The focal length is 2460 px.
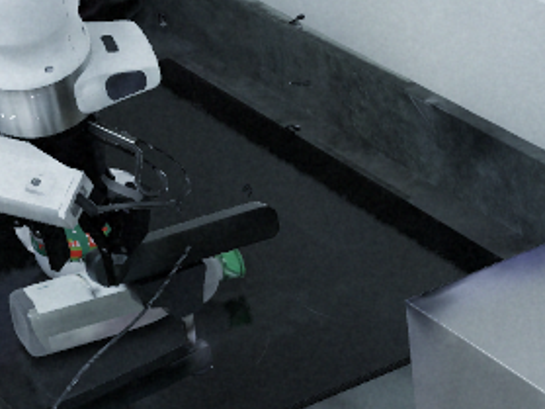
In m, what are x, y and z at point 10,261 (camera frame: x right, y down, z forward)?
(-0.272, 0.059, 2.574)

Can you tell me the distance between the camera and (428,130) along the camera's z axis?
8.547 ft

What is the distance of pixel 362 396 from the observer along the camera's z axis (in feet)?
7.439

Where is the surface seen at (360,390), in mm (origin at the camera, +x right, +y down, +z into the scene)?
(81, 172, 2277)

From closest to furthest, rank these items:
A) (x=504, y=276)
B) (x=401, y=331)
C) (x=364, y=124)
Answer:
(x=504, y=276) → (x=401, y=331) → (x=364, y=124)

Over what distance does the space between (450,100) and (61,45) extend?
0.865m

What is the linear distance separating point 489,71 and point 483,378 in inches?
43.75

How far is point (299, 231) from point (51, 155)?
74.3 centimetres

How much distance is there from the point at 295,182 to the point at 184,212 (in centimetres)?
12.8

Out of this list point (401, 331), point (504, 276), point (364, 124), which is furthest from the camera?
point (364, 124)

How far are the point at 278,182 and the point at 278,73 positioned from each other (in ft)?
0.773

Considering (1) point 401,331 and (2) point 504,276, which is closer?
(2) point 504,276

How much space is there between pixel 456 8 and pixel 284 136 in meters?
0.327

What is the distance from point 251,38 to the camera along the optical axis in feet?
9.511

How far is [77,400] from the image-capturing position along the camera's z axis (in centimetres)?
212.0

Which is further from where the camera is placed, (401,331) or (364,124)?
(364,124)

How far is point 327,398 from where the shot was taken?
2319mm

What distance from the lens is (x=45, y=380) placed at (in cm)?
234.6

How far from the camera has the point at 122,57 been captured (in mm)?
1835

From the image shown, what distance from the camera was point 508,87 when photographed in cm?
248.8

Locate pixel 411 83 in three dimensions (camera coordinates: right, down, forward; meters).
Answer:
(0.148, -0.130, 2.635)

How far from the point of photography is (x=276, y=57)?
2858 millimetres
